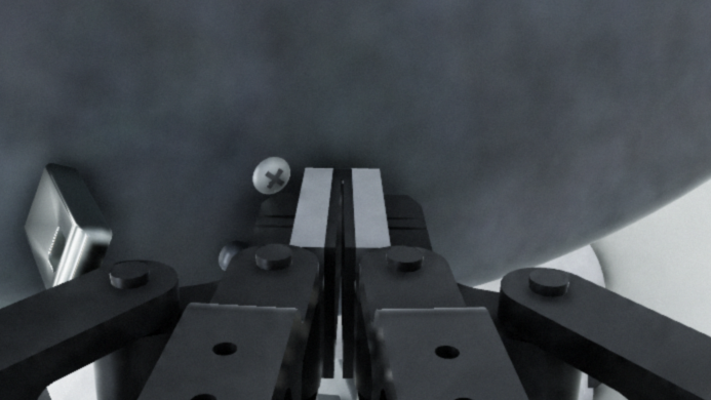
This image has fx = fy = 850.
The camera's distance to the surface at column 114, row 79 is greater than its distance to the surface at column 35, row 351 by 1.6 inches.
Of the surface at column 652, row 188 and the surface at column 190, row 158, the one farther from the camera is the surface at column 652, row 188.
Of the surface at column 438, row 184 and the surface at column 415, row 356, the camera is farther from the surface at column 438, row 184.
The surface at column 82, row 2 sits 5.0 inches from the camera.
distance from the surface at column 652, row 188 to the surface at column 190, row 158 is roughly 4.7 inches
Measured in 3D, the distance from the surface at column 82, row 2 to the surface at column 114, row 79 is 0.5 inches.
